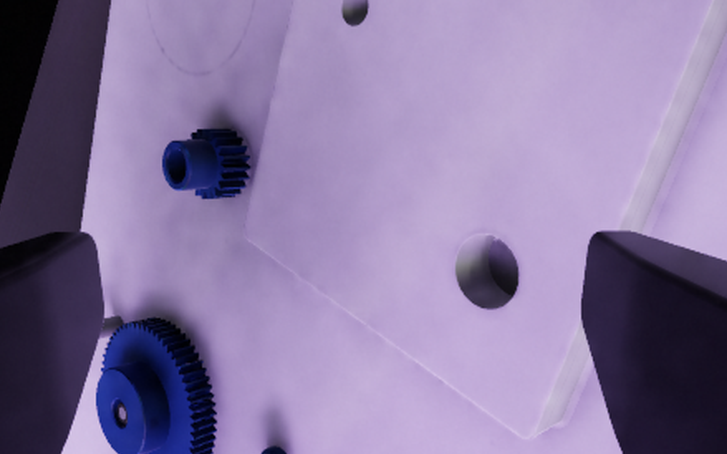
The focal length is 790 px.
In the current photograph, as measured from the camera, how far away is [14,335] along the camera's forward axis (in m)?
0.064

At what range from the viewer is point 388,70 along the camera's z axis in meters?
0.191

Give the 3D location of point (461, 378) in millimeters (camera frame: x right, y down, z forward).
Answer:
(23, 36, 186)

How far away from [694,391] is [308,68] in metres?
0.162

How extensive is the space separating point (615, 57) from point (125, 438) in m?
0.216

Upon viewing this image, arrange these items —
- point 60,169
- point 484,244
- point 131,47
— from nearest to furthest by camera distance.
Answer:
1. point 484,244
2. point 131,47
3. point 60,169

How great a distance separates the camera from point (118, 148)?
0.303m

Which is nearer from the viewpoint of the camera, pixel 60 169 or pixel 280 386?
pixel 280 386

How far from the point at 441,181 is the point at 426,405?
6.5cm

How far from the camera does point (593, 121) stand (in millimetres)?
157

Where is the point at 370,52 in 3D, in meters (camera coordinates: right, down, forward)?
(0.002, -0.043, 0.194)

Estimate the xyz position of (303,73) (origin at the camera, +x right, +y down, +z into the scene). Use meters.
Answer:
(-0.016, -0.041, 0.211)

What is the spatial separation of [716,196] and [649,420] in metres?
0.101

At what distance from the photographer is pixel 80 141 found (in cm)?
33.5

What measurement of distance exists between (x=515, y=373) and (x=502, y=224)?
0.033 meters

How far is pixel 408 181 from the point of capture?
0.625 feet

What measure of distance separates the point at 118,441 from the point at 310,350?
9.5cm

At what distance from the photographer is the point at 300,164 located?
215 mm

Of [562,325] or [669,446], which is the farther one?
[562,325]

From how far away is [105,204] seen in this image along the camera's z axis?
31.5cm

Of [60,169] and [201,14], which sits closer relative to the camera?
[201,14]

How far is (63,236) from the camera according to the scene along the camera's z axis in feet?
0.256

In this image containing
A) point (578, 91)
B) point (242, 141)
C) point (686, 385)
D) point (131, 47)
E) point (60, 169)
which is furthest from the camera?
point (60, 169)
